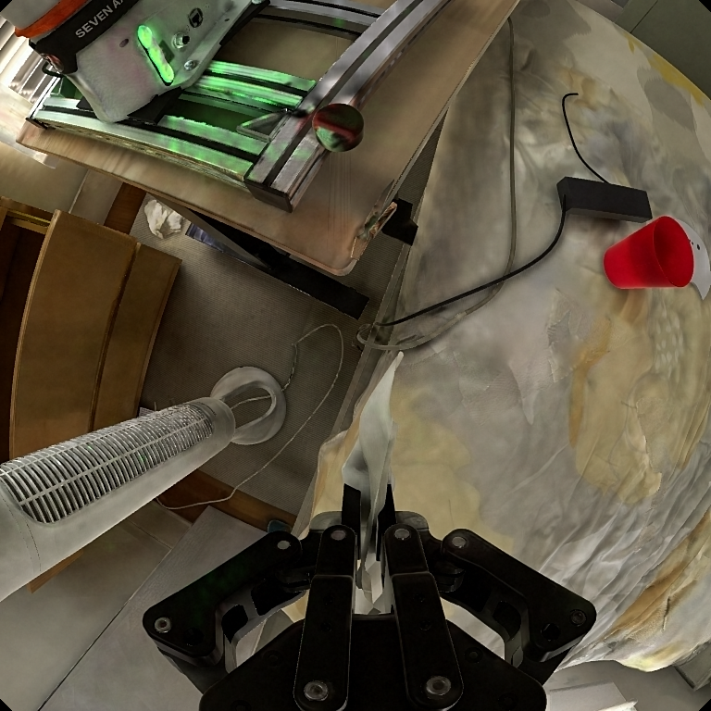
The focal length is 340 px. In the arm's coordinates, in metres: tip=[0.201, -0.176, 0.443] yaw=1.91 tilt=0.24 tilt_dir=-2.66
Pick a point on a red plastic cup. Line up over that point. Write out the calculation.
Red plastic cup: at (628, 262)
Spot straight below the gripper: (367, 379)
Offset right in the picture ≈ 0.294 m
Offset up in the picture ≈ 0.161 m
Picture right, in the arm's axes = (cos(yaw), sin(yaw)) = (cos(1.91), sin(1.91)) = (-0.333, 0.943)
Picture up, in the arm's axes = (-sin(yaw), cos(yaw)) = (-0.943, -0.333)
Move = offset right × picture right + offset up × picture up = 0.294 × (-0.333, 0.943) + 0.161 × (-0.943, -0.333) = (-0.250, 0.224) m
New position = tip + move = (0.201, -0.176) + (-0.250, 0.224) = (-0.049, 0.048) m
Distance to move = √((-0.250)² + 0.224²) = 0.336 m
Lined up to begin with (within 0.02 m)? 0.336 ≥ 0.02, so no
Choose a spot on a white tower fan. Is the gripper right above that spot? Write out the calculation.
White tower fan: at (38, 527)
Spot straight below the gripper: (367, 379)
Offset right in the picture ≈ -0.324 m
Offset up in the picture ≈ -0.114 m
Picture right, in the arm's axes = (cos(yaw), sin(yaw)) = (cos(1.91), sin(1.91)) = (-0.333, 0.943)
Picture up, in the arm's axes = (-sin(yaw), cos(yaw)) = (-0.943, -0.333)
Move = offset right × picture right + offset up × picture up = -0.324 × (-0.333, 0.943) + (-0.114) × (-0.943, -0.333) = (0.215, -0.268) m
New position = tip + move = (0.201, -0.176) + (0.215, -0.268) = (0.416, -0.444) m
Distance to move = √(0.215² + (-0.268)²) = 0.344 m
Lined up (within 0.02 m)? 0.344 ≥ 0.02, so no
